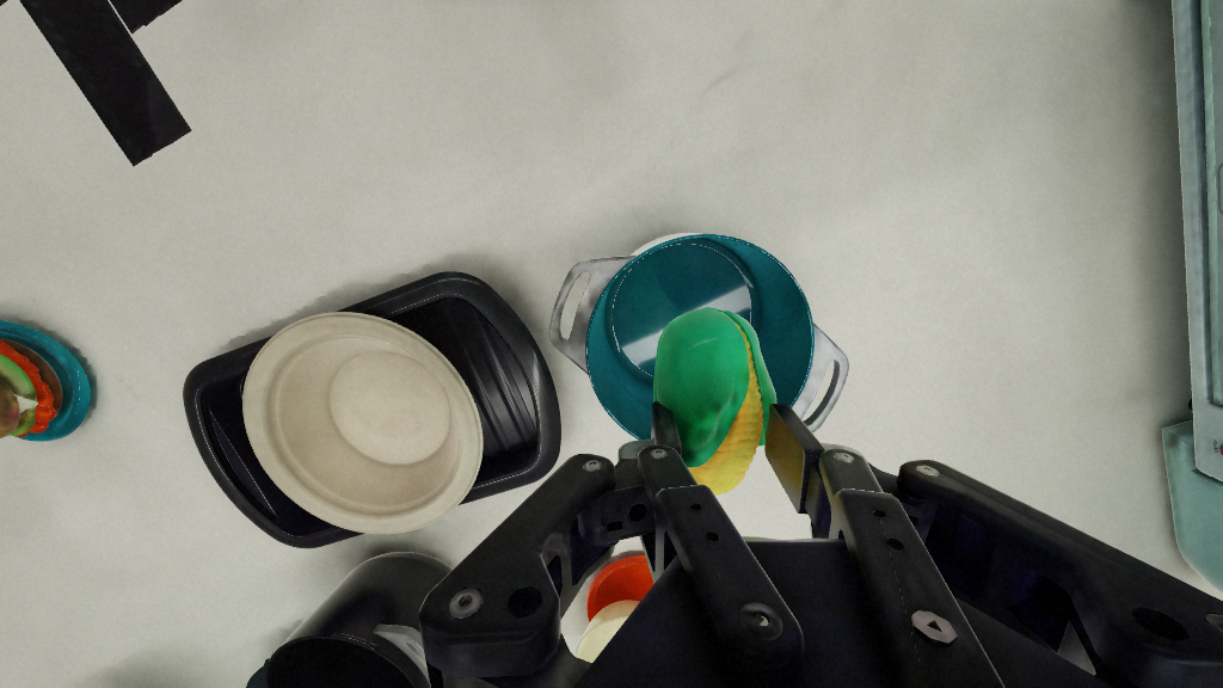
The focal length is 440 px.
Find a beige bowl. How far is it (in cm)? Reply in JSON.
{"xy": [315, 404], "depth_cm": 31.2}
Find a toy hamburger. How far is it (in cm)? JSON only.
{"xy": [49, 379], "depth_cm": 31.0}
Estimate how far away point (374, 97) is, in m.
0.27
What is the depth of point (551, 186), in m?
0.27
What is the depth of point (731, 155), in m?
0.26
